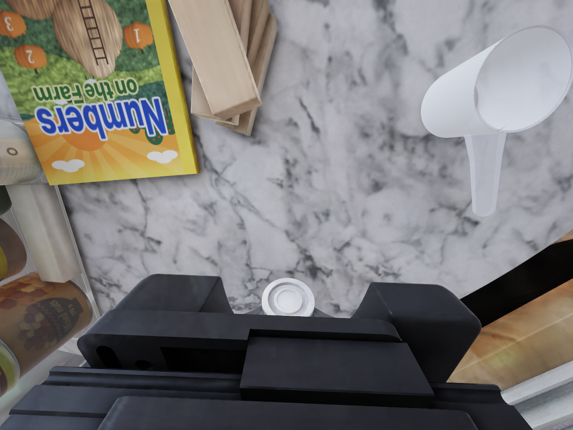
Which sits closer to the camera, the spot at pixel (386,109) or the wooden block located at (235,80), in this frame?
wooden block located at (235,80)

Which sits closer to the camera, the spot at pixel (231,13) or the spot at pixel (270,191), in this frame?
spot at pixel (231,13)

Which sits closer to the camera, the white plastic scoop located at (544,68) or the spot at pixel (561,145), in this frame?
white plastic scoop located at (544,68)

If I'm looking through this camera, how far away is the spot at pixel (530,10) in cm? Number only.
12.5

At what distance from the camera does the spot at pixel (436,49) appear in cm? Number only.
13.4

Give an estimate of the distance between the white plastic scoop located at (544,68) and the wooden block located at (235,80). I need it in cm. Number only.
16.7

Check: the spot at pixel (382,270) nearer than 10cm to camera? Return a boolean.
False

